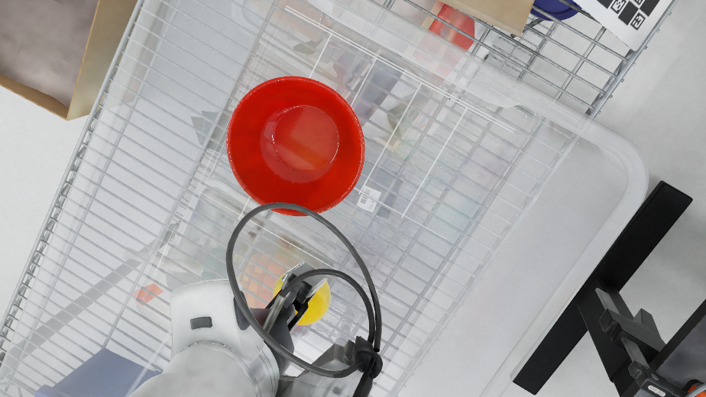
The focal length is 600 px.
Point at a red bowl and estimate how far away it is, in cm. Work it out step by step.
Pixel: (289, 142)
Opposite edges: (226, 132), (365, 153)
Size in the image = √((365 − 226)² + (153 − 132)²) = 141 px
Physical size ≈ 15.8 cm
Distance from the camera = focal length × physical size / size in the image = 600 × 15.8 / 141 = 67.2 cm
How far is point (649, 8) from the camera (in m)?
0.604
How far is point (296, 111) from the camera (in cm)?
70.9
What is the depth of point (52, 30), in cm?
126.3
